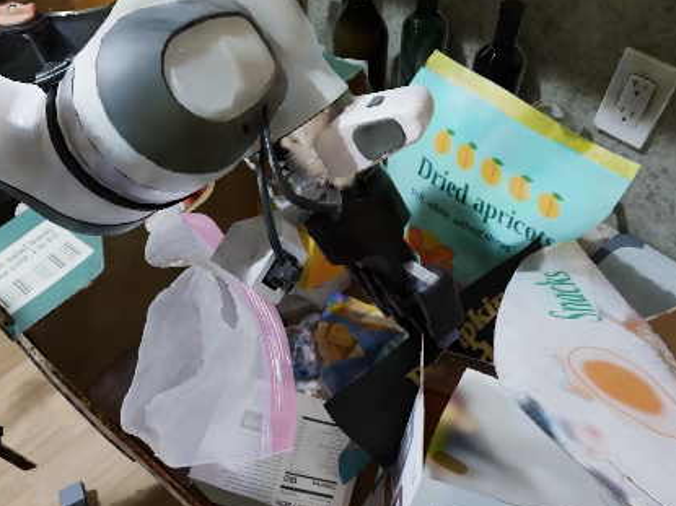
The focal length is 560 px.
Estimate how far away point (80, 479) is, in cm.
146.2
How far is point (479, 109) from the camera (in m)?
0.532
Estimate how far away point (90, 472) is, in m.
1.472
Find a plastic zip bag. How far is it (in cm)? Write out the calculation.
Position in the image: (214, 376)
Endpoints: (208, 218), (208, 463)
Span in pixels = 463 - 218 = 245 px
Physical span ~ 19.7 cm
Depth = focal length * physical span / span in pixels = 560 * 19.7 / 245 = 45.0 cm
